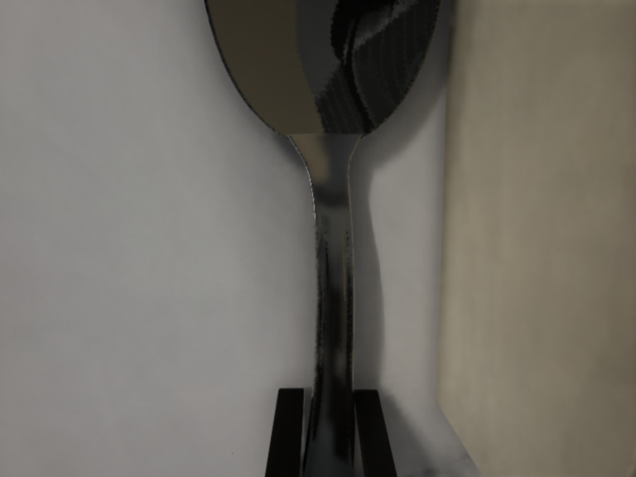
(1) What depth does the camera see the metal spoon at [339, 69] at in cm? Format: JSON
Solution: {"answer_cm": 7.8}
(2) What depth does the camera see the point at [225, 396] at in cm? Format: JSON
Solution: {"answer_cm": 9.6}
(3) What depth does the camera see the point at [513, 13] at in cm? Format: JSON
Solution: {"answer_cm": 6.3}
(4) What depth does the camera see the point at [125, 164] at in cm? Format: JSON
Solution: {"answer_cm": 7.7}
(5) What depth does the camera see the point at [399, 455] at in cm? Format: JSON
Solution: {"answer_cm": 11.9}
(6) What depth does the camera see the point at [315, 52] at in cm? Format: JSON
Solution: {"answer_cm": 7.6}
(7) In the actual world, the point at [120, 378] is how far from the metal spoon at [339, 69] in cm? Format: JSON
Solution: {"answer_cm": 9.2}
(8) Find the real distance, not the image one, between the point at [513, 13] and the point at [399, 455]. I need it in cm. Format: JSON
Solution: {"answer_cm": 12.8}
